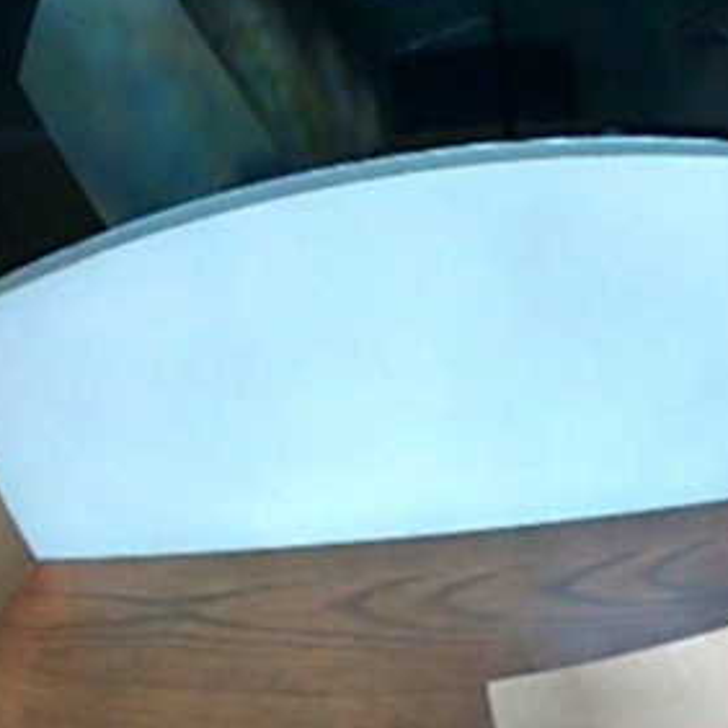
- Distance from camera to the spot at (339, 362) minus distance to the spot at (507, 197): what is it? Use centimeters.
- ~7.5 cm
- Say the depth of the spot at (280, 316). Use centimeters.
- ~50.1 cm
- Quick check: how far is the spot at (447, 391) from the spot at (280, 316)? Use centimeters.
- ~17.2 cm
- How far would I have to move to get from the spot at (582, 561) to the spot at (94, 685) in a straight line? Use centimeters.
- ~51.3 cm
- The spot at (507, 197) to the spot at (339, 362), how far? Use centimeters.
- ~21.2 cm
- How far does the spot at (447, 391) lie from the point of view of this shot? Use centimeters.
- ~50.1 cm
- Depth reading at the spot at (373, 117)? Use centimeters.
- ~46.1 cm
